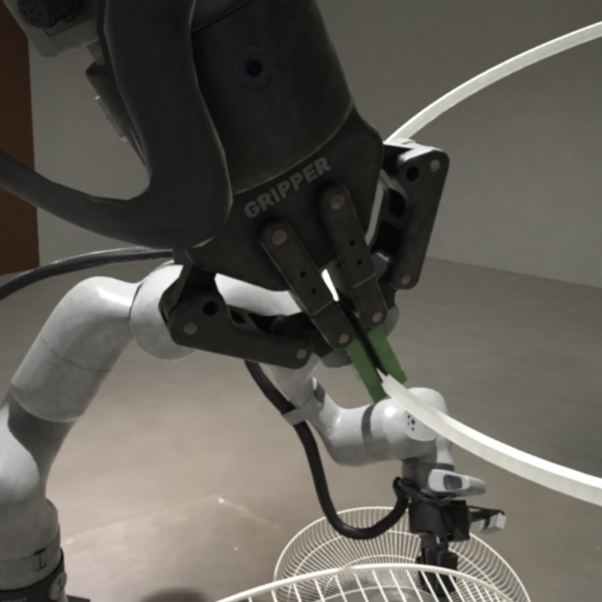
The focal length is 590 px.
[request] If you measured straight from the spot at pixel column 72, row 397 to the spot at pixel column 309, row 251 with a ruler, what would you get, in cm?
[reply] 69.2
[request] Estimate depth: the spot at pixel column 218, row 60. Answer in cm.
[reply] 15.7
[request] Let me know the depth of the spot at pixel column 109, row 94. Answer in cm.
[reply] 17.2
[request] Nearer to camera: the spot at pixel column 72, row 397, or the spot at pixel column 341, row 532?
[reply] spot at pixel column 72, row 397
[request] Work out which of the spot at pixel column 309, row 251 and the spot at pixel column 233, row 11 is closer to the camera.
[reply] spot at pixel column 233, row 11
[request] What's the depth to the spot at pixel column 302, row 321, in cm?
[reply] 24.6
